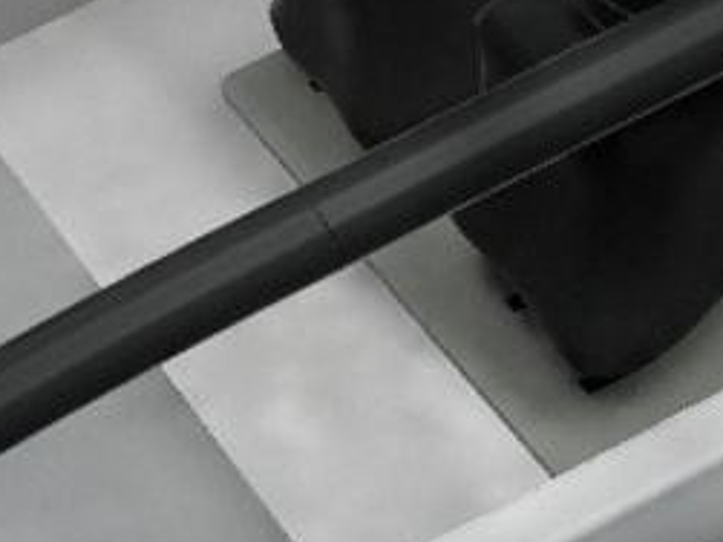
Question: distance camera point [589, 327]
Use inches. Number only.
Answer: 11.5

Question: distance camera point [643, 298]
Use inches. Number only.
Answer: 11.5

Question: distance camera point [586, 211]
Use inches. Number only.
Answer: 11.3

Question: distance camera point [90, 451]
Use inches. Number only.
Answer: 12.2

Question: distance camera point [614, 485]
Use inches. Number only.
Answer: 9.7

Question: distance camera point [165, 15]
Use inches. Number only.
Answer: 13.9

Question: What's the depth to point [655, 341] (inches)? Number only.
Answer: 11.6

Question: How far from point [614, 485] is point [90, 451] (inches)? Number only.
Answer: 3.0

